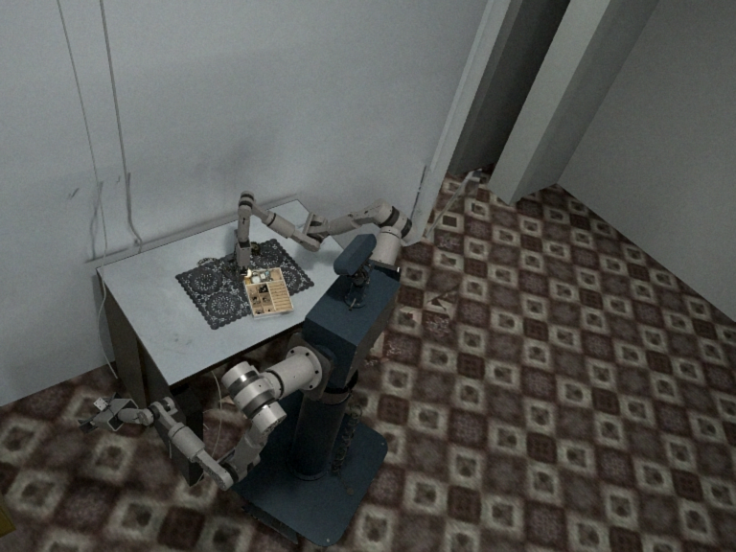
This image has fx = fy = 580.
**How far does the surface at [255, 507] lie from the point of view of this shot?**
Looks like 2.27 meters.

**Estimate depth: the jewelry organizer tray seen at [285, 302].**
2.21 meters from the camera.

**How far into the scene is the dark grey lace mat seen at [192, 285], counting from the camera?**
I'd estimate 2.20 meters.

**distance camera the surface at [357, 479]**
2.31 meters from the camera.

